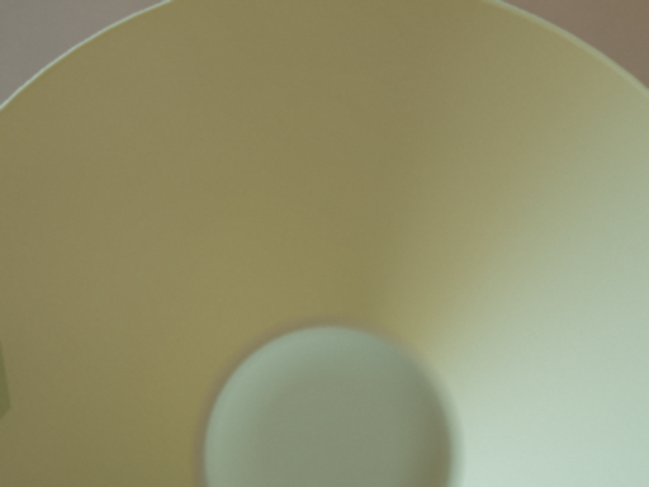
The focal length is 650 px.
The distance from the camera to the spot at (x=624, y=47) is 17.4 centimeters.
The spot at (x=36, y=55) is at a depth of 17.2 centimeters.
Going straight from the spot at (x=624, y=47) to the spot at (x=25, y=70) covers 15.8 centimeters.
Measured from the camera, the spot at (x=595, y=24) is 17.7 centimeters away.
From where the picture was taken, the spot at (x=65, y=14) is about 17.8 centimeters away.
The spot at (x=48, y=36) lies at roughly 17.5 centimeters from the camera.
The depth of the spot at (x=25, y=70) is 16.9 centimeters.
